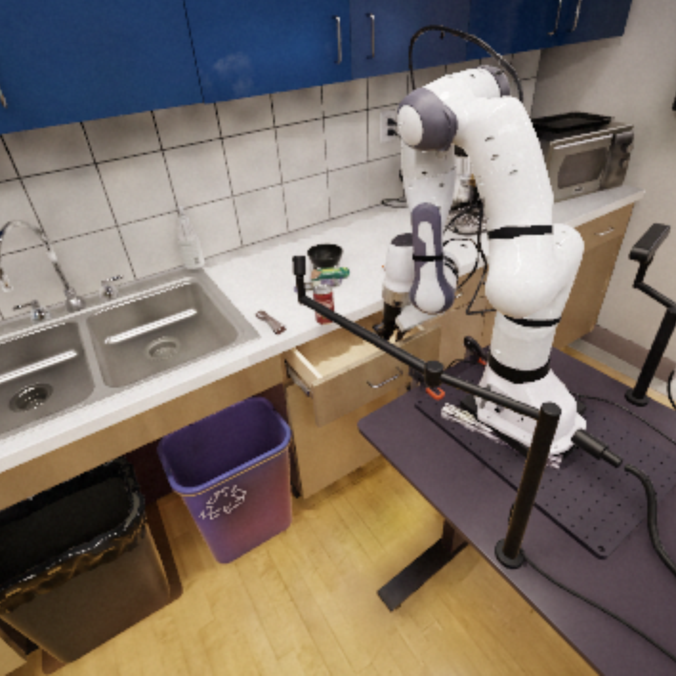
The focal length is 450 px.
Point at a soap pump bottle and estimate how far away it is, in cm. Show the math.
Position in the image: (188, 232)
Endpoints: (179, 204), (195, 268)
Apparent span = sqrt((195 - 179)^2 + (268 - 204)^2) = 66 px
True span ≈ 22.7 cm
Depth = focal length * true span / apparent span = 450 * 22.7 / 66 = 154.8 cm
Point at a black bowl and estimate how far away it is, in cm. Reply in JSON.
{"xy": [319, 256], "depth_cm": 156.0}
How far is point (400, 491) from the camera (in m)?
1.752
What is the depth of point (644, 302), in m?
2.094
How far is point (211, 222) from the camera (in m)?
1.619
